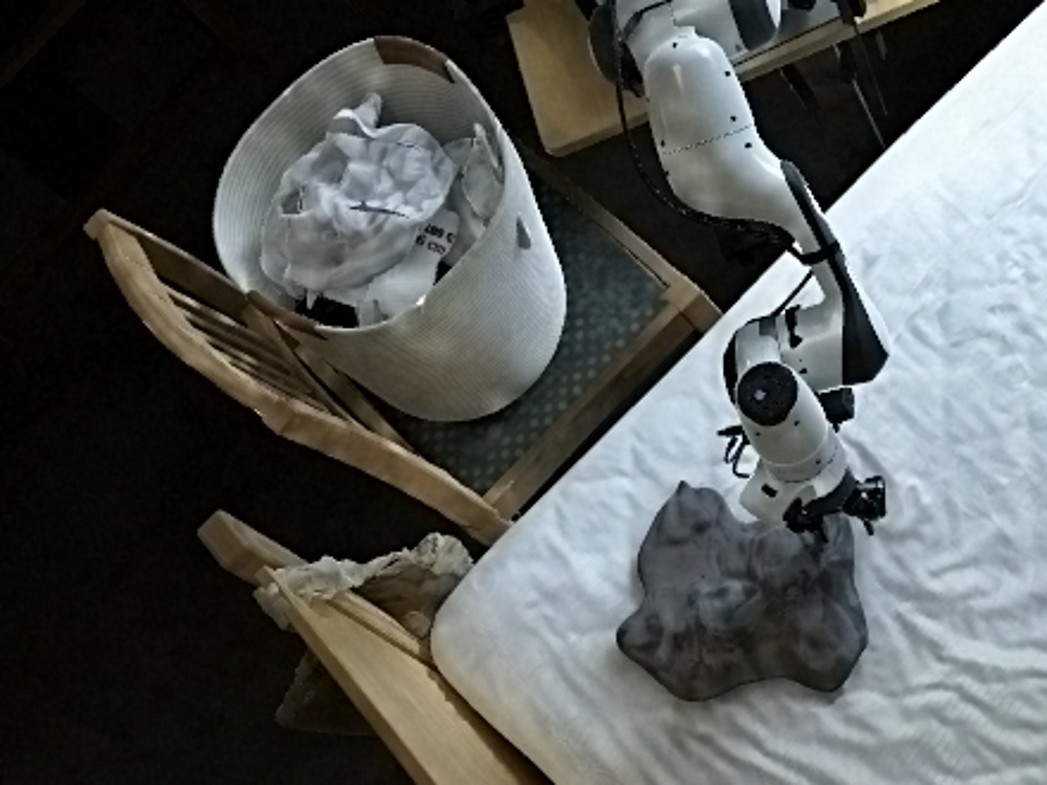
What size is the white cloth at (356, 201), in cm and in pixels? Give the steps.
Real size ≈ 27.9 cm
Endpoints: (277, 292), (420, 128)
Size in the image = √((420 − 277)² + (292 − 128)²) = 218 px
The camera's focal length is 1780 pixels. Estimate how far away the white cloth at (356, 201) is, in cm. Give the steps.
Depth = focal length × real size ÷ size in the image = 1780 × 27.9 ÷ 218 = 227.8 cm
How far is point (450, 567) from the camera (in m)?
2.422
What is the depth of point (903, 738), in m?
2.115
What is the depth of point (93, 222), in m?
2.287
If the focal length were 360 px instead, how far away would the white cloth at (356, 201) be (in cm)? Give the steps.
Depth = focal length × real size ÷ size in the image = 360 × 27.9 ÷ 218 = 46.1 cm
